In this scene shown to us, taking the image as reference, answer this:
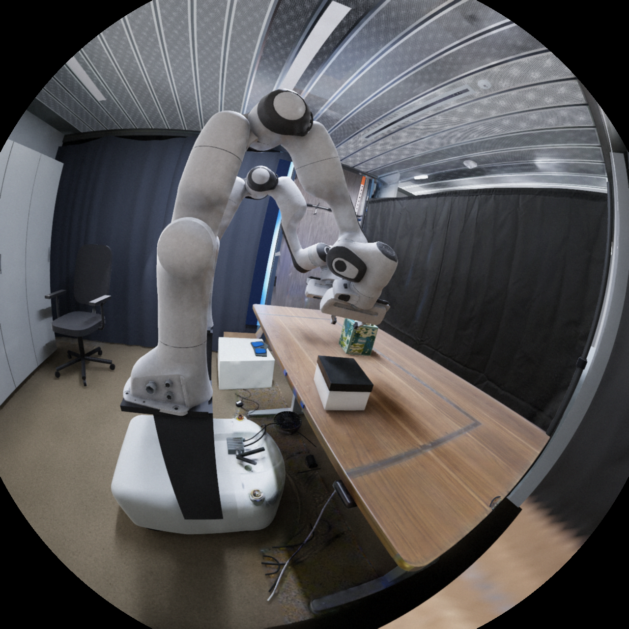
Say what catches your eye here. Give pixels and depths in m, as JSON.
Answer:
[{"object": "white block", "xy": [240, 367], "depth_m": 1.973}, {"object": "black lid", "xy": [341, 380], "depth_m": 0.580}]

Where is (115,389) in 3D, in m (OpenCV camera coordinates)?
(-1.652, 0.621, 1.479)

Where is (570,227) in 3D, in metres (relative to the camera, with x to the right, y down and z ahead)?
(0.877, -0.297, 0.460)

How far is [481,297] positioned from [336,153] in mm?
797

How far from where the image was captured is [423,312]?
3.765ft

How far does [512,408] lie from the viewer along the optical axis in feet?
2.16

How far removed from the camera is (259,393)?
2039mm

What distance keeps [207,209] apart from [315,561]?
4.516 ft

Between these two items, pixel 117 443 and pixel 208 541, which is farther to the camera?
pixel 117 443

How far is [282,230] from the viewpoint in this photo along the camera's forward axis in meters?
0.99

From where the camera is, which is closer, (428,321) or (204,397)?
(204,397)

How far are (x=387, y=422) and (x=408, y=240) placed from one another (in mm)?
1061

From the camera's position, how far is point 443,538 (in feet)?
0.76

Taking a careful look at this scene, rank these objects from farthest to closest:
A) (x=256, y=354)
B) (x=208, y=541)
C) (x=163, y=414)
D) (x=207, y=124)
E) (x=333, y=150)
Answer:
(x=256, y=354)
(x=208, y=541)
(x=333, y=150)
(x=163, y=414)
(x=207, y=124)

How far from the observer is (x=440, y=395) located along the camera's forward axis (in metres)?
0.73

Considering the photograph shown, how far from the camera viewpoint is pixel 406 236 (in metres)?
1.29

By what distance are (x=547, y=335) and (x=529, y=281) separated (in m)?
0.21

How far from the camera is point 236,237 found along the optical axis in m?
2.35
